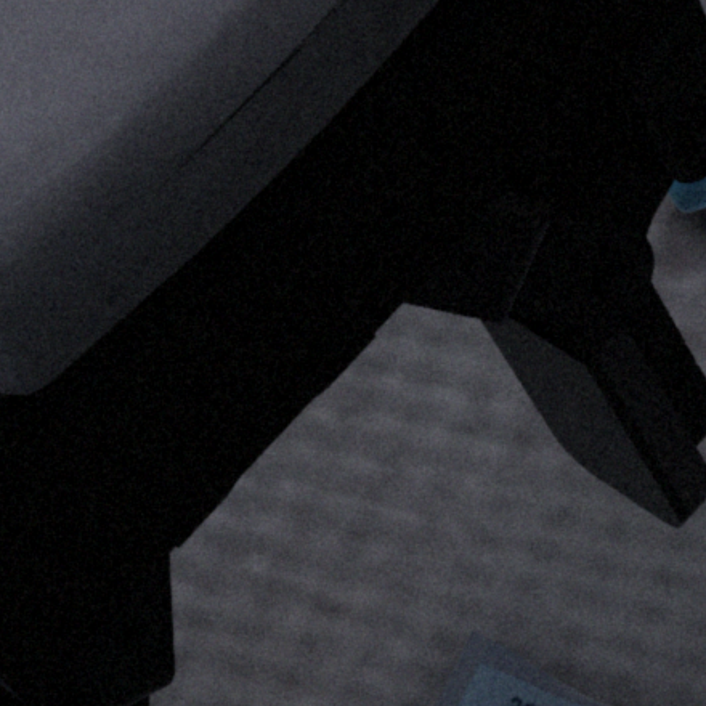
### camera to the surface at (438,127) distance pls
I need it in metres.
0.312m

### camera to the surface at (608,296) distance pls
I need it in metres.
0.439m

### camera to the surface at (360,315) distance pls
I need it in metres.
0.316m

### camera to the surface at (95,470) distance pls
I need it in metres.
0.304m

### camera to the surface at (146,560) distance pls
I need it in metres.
0.312m

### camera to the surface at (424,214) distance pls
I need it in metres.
0.316m

